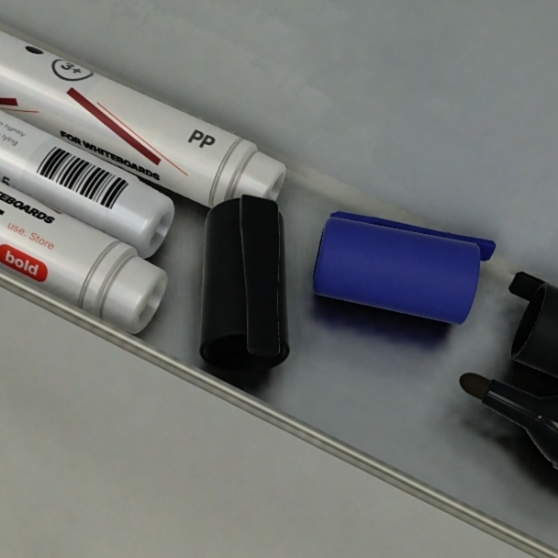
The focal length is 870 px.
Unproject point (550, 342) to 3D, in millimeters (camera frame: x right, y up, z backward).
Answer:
(51, -12, -162)

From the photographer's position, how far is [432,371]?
0.17 m

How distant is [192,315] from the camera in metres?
0.17

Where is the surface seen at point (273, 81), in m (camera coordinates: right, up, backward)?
(-0.001, 0.039, -0.174)

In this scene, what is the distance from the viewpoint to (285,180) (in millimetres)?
192

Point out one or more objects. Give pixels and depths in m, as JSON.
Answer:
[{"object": "black cap", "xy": [251, 344], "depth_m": 0.149}, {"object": "blue cap", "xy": [359, 250], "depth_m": 0.165}]

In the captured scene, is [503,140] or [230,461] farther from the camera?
[230,461]

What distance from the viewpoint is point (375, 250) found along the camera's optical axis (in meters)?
0.17

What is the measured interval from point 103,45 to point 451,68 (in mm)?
77

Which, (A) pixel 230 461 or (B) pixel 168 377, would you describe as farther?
(A) pixel 230 461

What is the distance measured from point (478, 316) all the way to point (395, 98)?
4.8 centimetres

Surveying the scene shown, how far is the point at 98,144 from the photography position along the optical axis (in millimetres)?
179

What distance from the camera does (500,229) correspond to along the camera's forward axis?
0.18m

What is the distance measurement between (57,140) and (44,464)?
0.29 m

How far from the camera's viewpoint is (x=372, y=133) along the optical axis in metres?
0.17

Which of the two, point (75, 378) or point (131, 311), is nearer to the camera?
point (131, 311)

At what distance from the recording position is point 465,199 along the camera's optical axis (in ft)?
0.57
